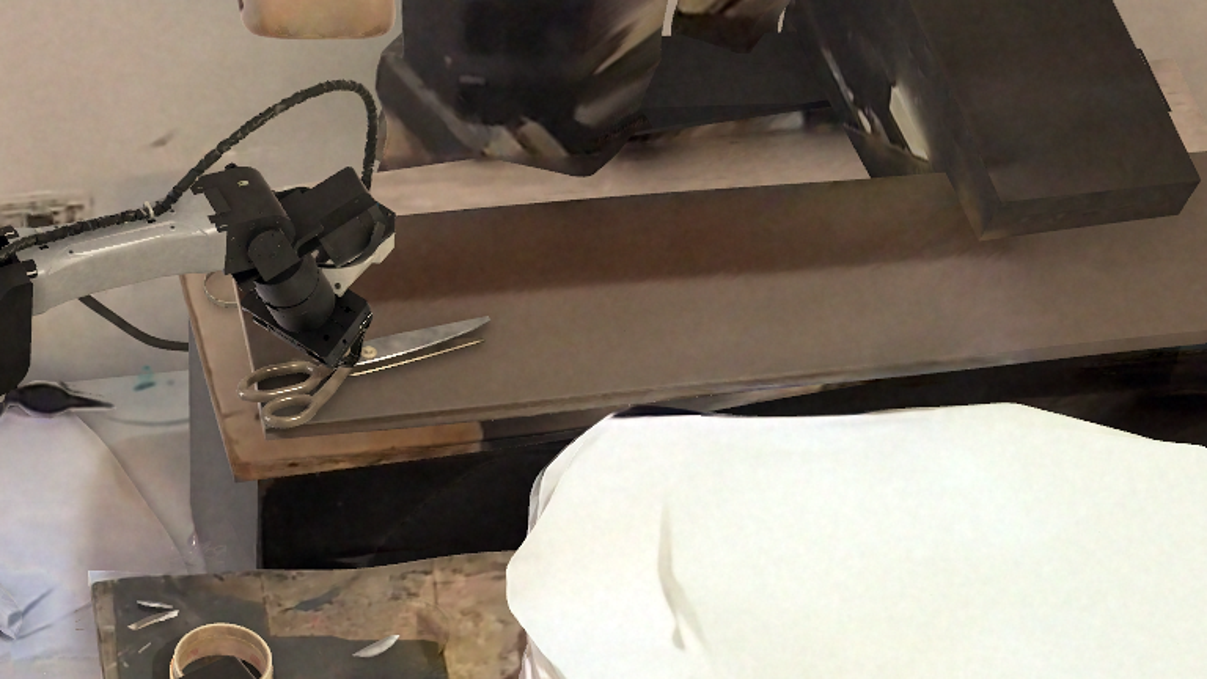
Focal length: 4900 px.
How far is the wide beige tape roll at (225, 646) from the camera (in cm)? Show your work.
Actual span ≈ 7.0 cm
Edges: (183, 651), (262, 655)
Span in the image = √((262 - 183)² + (655 - 651)²) = 79 px
Distance from the camera = focal length × actual span / span in the image = 4900 × 7.0 / 79 = 434.2 cm
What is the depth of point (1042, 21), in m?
4.699
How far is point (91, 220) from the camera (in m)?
4.077
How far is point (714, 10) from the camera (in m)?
4.971
